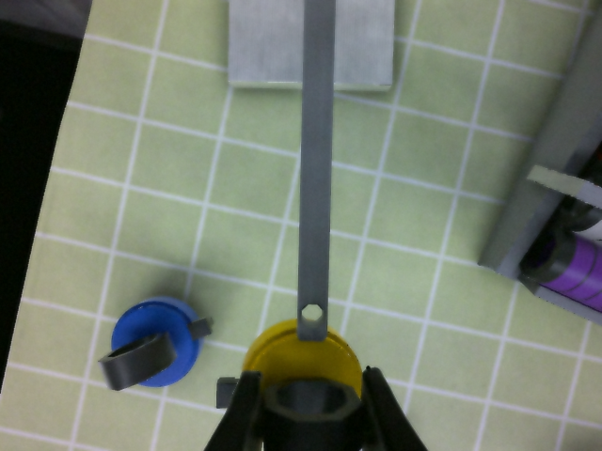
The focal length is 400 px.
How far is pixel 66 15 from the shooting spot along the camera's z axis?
414 mm

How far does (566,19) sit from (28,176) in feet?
3.621

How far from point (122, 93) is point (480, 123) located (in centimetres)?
20.8

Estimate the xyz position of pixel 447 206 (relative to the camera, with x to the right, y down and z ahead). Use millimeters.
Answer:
(86, -11, 234)

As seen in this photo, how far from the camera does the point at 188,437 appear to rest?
0.780 ft

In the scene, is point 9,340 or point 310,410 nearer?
point 310,410

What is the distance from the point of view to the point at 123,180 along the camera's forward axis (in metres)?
0.233

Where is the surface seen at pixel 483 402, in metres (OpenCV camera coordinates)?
(0.109, 0.106, 0.239)

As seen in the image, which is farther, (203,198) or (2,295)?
(2,295)

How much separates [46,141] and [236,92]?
3.111 ft

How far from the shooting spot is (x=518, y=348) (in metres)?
0.238

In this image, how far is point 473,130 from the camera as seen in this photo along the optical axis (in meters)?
0.233

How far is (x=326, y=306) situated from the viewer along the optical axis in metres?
0.116

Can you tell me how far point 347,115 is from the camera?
0.232 m

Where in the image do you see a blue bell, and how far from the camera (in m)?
[147,358], 0.177 m

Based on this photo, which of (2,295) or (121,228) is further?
(2,295)

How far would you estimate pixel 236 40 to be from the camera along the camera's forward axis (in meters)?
0.217

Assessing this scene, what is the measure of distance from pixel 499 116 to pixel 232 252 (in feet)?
0.575

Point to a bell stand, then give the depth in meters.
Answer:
[277, 50], 0.217 meters
